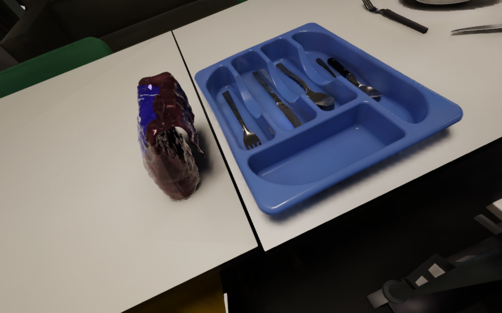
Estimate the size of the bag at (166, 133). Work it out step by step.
True size: about 17.5 cm
Edges: (152, 76), (183, 198)
Apparent size = sqrt((183 - 152)^2 + (198 - 76)^2) = 126 px
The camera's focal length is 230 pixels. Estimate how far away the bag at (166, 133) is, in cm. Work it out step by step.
Distance = focal length * true size / apparent size = 230 * 17.5 / 126 = 31.9 cm
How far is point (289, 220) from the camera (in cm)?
29.2
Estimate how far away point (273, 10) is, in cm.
66.8
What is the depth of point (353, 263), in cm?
88.5
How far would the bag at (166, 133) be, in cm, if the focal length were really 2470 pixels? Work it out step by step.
Distance = focal length * true size / apparent size = 2470 * 17.5 / 126 = 343.1 cm
